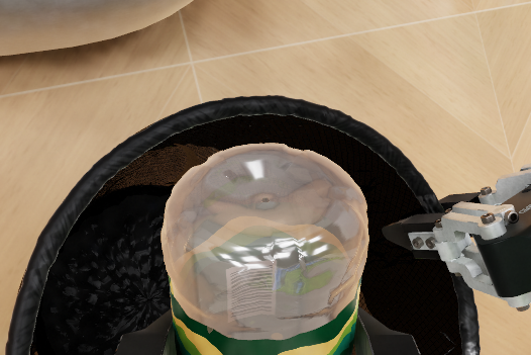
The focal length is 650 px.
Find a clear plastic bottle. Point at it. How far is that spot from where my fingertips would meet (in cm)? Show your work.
Where the fingertips would meet: pixel (264, 311), depth ≈ 21.4 cm
Clear plastic bottle: pixel (249, 288), depth ≈ 15.0 cm
Ahead = object depth - fingertip depth = 15.0 - 21.4 = -6.4 cm
Right of the fingertips ≈ -0.4 cm
Down from the fingertips ≈ -2.0 cm
Straight-line distance = sqrt(ahead^2 + right^2 + down^2) = sqrt((-6.4)^2 + (-0.4)^2 + (-2.0)^2) = 6.7 cm
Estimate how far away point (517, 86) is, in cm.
88.0
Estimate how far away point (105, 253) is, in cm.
51.9
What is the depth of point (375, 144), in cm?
32.9
